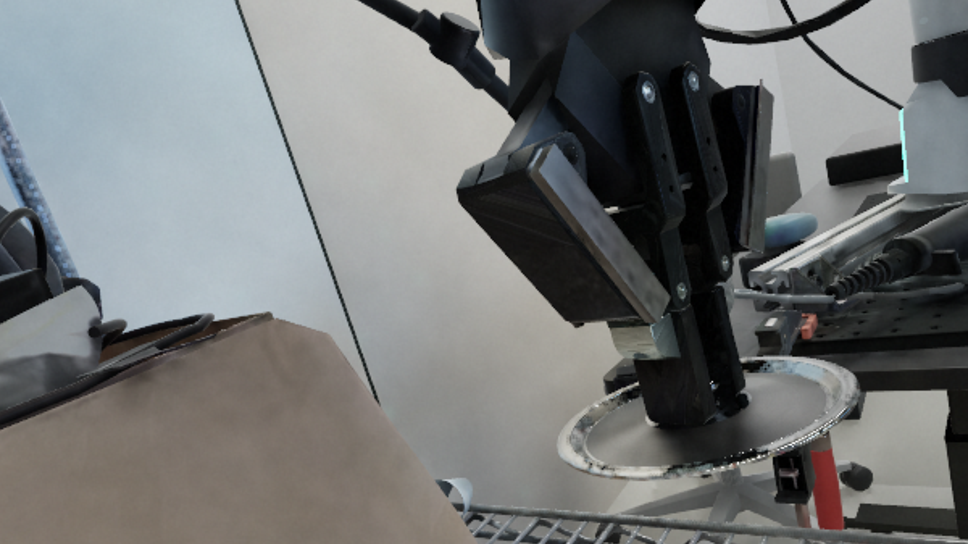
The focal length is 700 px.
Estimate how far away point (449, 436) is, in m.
1.356
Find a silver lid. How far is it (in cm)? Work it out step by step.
Location: (771, 417)
Endpoints: (559, 454), (859, 385)
Size in pixels = √((859 − 559)² + (454 − 385)²) = 308 px
True size ≈ 9.5 cm
Depth = focal length × true size ÷ size in pixels = 700 × 9.5 ÷ 308 = 21.6 cm
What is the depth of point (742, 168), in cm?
23.7
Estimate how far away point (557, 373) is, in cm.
169.9
